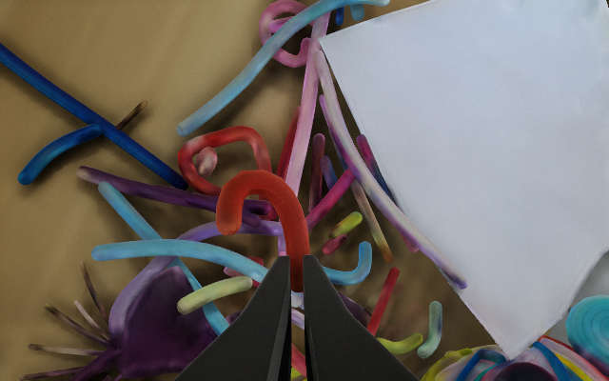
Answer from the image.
Query: Along the approach vector, what's the offset from the TCP to the blue pipe cleaner at (54, 94)?
Result: About 9.8 cm.
Query: Estimate how far the blue pipe cleaner at (54, 94) sits to the left or right of the gripper tips.
Result: 10.4 cm to the left.
Query: The short pale green strip at (185, 309): how far in front of the fingers, along the direction the hand points?
Result: About 4.1 cm.
Query: Is the tool tip left of the short pale green strip at (185, 309)? (yes/no)
Result: No.
